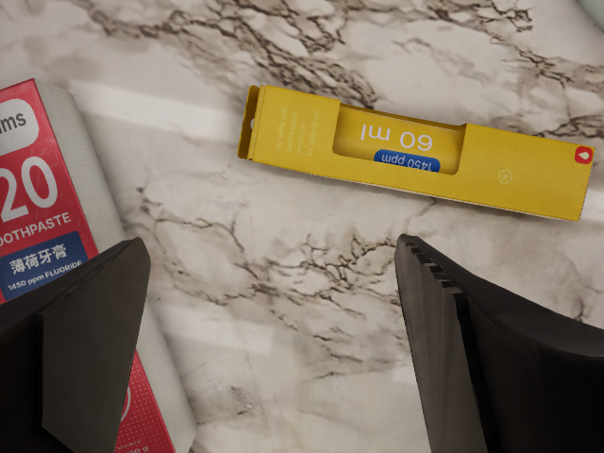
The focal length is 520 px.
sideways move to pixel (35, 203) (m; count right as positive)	-0.113
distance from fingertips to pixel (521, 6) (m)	0.213
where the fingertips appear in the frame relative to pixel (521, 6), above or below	below
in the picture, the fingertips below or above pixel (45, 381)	above
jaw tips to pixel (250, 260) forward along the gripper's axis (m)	0.066
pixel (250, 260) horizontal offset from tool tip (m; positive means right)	-0.018
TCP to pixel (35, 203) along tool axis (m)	0.067
